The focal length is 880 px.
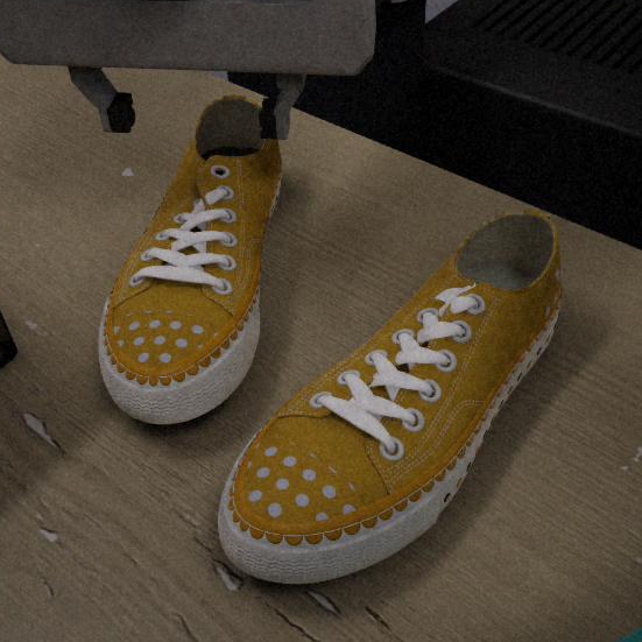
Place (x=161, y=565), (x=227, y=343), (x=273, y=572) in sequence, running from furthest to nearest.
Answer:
(x=227, y=343) → (x=161, y=565) → (x=273, y=572)

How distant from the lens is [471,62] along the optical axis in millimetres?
894

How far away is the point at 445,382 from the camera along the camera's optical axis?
415mm

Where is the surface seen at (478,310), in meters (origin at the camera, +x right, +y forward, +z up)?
(0.077, 0.431, 0.005)

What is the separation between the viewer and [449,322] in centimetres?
42.7

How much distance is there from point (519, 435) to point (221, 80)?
405mm

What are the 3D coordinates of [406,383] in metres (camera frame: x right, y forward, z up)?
(0.039, 0.406, -0.029)

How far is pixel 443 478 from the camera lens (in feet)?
1.308

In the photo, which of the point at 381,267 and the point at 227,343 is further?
the point at 381,267

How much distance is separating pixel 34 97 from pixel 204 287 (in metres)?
0.334

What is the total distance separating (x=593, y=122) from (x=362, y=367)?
0.502m

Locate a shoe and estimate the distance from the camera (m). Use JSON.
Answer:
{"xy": [183, 283], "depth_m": 0.467}

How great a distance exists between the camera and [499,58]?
897 mm

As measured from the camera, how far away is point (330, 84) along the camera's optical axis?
0.793 metres

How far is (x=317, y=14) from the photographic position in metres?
0.427

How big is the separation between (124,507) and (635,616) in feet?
0.777

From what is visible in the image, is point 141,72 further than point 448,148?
No

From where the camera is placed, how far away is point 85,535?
1.369 ft
